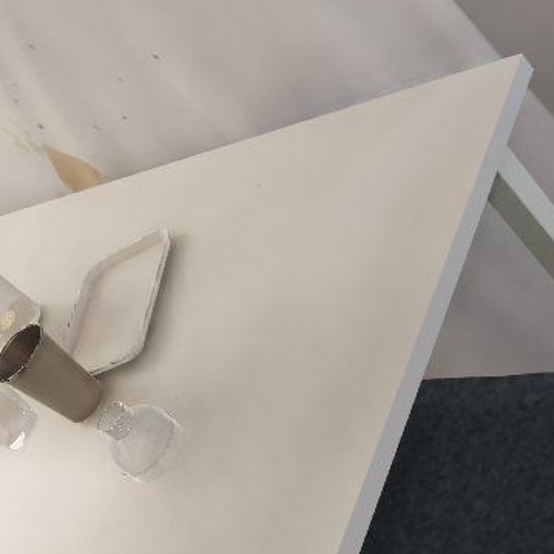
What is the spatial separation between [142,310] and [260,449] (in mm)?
384

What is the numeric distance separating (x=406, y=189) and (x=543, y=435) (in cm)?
77.9

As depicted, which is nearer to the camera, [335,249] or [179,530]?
[179,530]

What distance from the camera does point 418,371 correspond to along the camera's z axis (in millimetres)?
942

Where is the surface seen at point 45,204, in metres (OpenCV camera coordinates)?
(-0.436, -0.137, 1.807)

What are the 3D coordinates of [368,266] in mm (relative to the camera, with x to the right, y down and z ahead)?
(95, -11, 1060)

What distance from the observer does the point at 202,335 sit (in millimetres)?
1182

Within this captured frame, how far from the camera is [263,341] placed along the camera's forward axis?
1096 mm

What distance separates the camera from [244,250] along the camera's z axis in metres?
1.24

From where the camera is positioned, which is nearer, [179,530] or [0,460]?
[179,530]

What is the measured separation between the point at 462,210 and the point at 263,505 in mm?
357

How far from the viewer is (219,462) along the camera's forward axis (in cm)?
101.4

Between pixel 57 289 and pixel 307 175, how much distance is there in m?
0.50

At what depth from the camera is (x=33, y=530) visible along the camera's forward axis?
1159 millimetres

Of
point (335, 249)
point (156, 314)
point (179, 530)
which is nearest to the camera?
point (179, 530)

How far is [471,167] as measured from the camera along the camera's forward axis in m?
1.05

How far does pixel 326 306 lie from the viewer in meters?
1.06
